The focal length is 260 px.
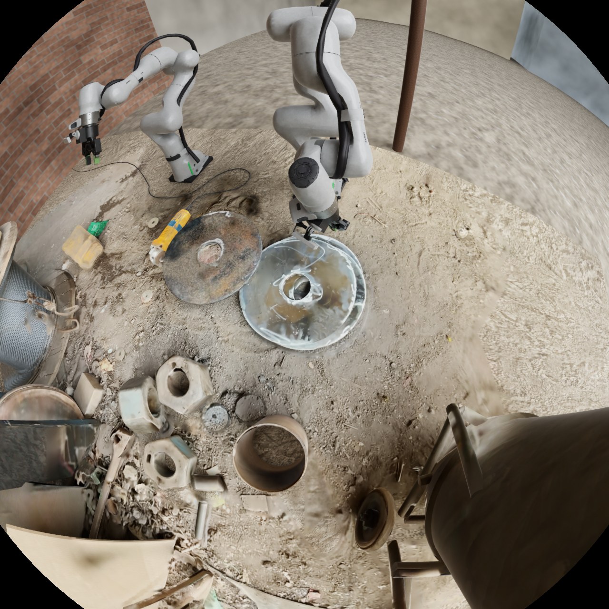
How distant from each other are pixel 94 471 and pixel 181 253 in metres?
0.888

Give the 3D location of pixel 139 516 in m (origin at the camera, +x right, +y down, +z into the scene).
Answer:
(-0.557, 0.716, 0.536)

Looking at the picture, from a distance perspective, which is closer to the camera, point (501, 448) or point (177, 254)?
point (501, 448)

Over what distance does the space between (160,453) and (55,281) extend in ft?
3.699

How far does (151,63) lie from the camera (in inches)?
23.03

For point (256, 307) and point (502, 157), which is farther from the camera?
point (502, 157)

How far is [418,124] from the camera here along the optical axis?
1239 mm

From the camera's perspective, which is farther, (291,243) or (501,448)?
(291,243)

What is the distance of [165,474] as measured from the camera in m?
0.586

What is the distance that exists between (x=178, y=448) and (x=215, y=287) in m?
0.509

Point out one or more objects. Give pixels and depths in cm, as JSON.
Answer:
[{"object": "rusty steel pipe", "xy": [263, 482], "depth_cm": 49.0}, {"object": "yellow plastic jerry can", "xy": [83, 244], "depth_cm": 91.7}, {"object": "rusty metal disc", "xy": [185, 253], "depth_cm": 83.8}, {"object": "hexagonal metal block", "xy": [168, 372], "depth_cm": 67.1}, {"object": "sand coloured block", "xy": [90, 398], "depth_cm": 67.1}]

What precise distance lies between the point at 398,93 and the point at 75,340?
2.575 meters

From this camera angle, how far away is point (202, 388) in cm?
65.9

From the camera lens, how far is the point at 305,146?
0.525 meters

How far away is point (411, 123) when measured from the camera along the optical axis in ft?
4.068

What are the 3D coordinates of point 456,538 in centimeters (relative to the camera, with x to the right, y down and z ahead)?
(25.4, 38.9, 25.0)

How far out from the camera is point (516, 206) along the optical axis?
0.985m

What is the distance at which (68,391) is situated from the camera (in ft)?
2.307
